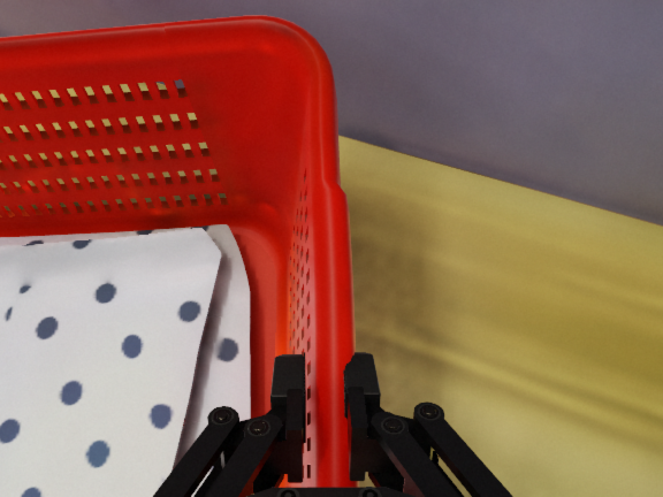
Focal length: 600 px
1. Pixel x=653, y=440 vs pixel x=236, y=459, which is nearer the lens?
pixel x=236, y=459
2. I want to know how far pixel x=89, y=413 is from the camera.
around 24.7 cm
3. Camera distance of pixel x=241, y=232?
around 29.5 cm
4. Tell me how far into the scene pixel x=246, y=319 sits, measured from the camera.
around 26.7 cm
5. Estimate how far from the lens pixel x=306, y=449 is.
around 18.0 cm
